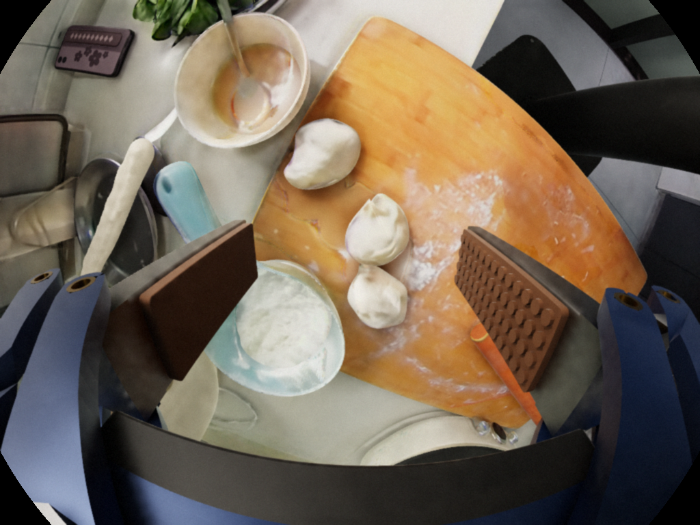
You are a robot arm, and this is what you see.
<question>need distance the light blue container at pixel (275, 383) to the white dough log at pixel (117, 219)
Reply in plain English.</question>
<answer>Straight-line distance, the light blue container at pixel (275, 383) to the white dough log at pixel (117, 219): 0.281 meters.</answer>
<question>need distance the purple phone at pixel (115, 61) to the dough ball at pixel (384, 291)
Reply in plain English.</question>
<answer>Straight-line distance, the purple phone at pixel (115, 61) to the dough ball at pixel (384, 291): 0.484 meters.</answer>
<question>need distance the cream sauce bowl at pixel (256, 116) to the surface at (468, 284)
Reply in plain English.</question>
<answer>Straight-line distance, the cream sauce bowl at pixel (256, 116) to the surface at (468, 284): 0.260 meters.</answer>
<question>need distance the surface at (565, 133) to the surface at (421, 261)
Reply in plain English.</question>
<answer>Straight-line distance, the surface at (565, 133) to the surface at (421, 261): 0.515 meters.</answer>
